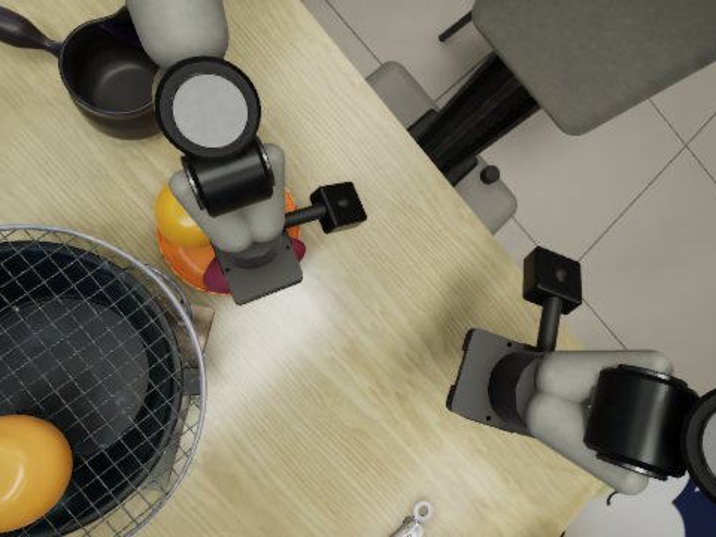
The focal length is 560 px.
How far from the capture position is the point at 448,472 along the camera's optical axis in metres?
0.667

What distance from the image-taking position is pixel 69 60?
0.563 m

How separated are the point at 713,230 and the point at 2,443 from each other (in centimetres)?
184.1

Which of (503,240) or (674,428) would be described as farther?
(503,240)

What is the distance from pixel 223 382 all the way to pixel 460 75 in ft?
3.909

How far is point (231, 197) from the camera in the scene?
16.15 inches

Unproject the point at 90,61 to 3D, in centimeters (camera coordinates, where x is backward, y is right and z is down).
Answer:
(-61.4, -28.1, -21.8)

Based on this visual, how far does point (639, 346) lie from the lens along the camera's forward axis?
1.557 metres

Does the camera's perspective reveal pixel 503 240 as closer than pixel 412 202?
No

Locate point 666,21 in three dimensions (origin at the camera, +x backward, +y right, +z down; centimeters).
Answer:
(-37.3, 21.4, -17.2)

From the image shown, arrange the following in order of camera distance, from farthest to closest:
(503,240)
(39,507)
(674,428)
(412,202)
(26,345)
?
(503,240), (412,202), (26,345), (39,507), (674,428)

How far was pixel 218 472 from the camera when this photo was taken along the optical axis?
0.620 m

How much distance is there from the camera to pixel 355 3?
4.873ft

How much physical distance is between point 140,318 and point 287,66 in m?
0.341

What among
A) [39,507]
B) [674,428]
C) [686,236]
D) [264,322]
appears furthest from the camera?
[686,236]

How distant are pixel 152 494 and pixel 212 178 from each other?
38.2 centimetres

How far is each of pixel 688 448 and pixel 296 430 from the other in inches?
17.74

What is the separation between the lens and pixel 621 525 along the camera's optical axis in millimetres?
625

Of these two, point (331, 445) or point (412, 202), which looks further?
point (412, 202)

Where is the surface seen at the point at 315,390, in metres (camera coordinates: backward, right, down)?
(-0.647, -0.048, 0.139)

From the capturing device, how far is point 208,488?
24.28 inches

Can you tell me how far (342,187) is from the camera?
20.95 inches

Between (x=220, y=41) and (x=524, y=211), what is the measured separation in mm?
1295
